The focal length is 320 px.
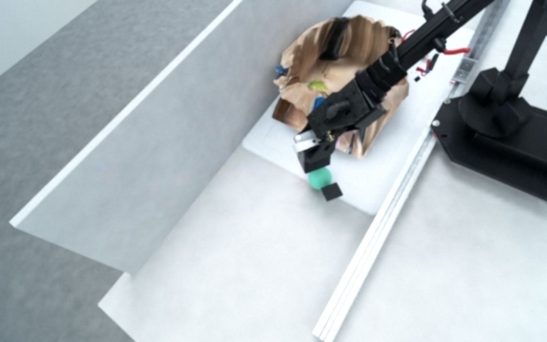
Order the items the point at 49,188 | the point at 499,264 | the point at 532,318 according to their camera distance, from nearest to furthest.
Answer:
the point at 49,188, the point at 532,318, the point at 499,264

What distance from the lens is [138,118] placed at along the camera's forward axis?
0.425 meters

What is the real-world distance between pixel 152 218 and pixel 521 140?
2.037 feet

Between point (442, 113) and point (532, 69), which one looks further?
point (532, 69)

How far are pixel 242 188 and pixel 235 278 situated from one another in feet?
0.557

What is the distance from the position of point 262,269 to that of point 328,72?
46.2 centimetres

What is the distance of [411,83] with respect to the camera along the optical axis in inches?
27.45

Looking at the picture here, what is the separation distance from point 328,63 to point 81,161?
22.38 inches

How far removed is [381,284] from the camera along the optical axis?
516 millimetres

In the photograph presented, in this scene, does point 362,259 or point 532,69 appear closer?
point 362,259

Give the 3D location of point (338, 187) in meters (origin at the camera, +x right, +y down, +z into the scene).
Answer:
(0.110, 0.028, 0.540)

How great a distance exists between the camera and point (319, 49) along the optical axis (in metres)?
0.725

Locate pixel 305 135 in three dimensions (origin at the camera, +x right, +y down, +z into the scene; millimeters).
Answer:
(45, -51, 459)

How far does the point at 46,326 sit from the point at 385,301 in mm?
1390

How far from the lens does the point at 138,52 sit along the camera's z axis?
2036 millimetres

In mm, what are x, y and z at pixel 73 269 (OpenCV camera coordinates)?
(-855, 420, 1382)

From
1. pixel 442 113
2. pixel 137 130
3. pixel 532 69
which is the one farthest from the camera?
pixel 532 69

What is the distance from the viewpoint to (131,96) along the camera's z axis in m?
1.850

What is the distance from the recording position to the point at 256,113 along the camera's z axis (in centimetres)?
68.5

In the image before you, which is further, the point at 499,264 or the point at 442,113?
the point at 442,113

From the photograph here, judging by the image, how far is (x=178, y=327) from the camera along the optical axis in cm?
52.3

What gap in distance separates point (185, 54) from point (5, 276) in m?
1.549

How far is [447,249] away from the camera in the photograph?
1.734ft
